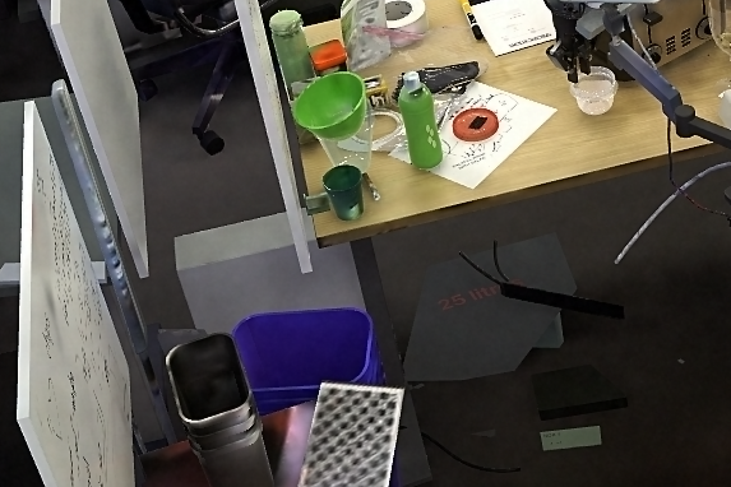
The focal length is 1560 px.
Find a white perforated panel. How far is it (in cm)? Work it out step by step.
Pixel: (359, 451)
Endpoints: (310, 429), (395, 443)
Apparent size = sqrt((395 - 310)^2 + (443 - 429)^2) = 86 px
Real size ≈ 16.1 cm
Distance from the camera = focal length * real size / apparent size = 1560 * 16.1 / 86 = 292.0 cm
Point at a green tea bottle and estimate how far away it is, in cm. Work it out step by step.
Pixel: (420, 153)
Endpoints: (405, 129), (436, 123)
Apparent size = sqrt((436 - 405)^2 + (129 - 123)^2) = 32 px
Real size ≈ 6.0 cm
Distance from the camera = focal length * real size / apparent size = 1560 * 6.0 / 32 = 292.5 cm
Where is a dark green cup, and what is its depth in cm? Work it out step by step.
Pixel: (346, 208)
Endpoints: (341, 165), (345, 220)
Apparent size = sqrt((345 - 341)^2 + (220 - 165)^2) = 55 px
Real size ≈ 10.4 cm
Distance from the camera = focal length * real size / apparent size = 1560 * 10.4 / 55 = 295.0 cm
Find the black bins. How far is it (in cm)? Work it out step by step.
Pixel: (214, 376)
Endpoints: (183, 428), (256, 405)
Apparent size = sqrt((256 - 183)^2 + (428 - 405)^2) = 77 px
Real size ≈ 12.5 cm
Distance from the camera = focal length * real size / apparent size = 1560 * 12.5 / 77 = 253.2 cm
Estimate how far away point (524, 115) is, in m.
3.135
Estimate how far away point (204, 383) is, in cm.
274.8
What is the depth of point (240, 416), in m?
2.563
